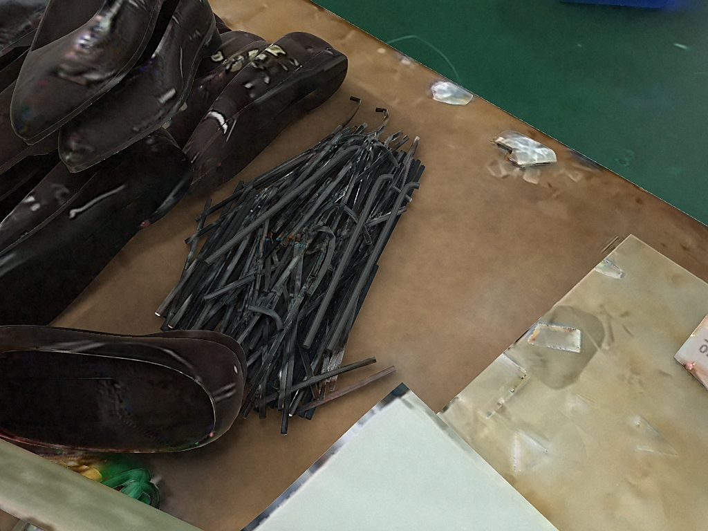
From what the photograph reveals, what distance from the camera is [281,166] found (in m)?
0.580

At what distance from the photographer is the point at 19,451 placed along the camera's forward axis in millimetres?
360

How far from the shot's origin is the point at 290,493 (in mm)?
331

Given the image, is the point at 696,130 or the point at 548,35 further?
the point at 548,35

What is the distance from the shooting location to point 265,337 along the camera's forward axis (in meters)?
0.454

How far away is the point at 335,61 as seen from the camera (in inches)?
23.74

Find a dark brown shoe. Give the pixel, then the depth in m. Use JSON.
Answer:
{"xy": [315, 75], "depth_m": 0.588}

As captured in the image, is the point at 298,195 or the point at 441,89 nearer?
the point at 298,195

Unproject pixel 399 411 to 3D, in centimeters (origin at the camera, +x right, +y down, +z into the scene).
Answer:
(2.8, 9.0, 35.8)

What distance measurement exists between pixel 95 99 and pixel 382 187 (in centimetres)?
26.7

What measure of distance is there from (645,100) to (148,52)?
1563mm

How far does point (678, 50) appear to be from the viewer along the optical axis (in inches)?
71.90

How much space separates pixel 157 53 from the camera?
1.495 feet

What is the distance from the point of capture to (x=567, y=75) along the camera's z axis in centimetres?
176.6

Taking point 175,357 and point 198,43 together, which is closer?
point 175,357

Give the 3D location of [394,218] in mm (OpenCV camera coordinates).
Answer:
(36, -42, 521)

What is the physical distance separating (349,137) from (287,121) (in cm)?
7.5

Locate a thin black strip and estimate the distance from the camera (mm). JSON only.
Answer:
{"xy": [350, 150], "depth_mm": 564}

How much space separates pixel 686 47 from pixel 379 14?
984mm
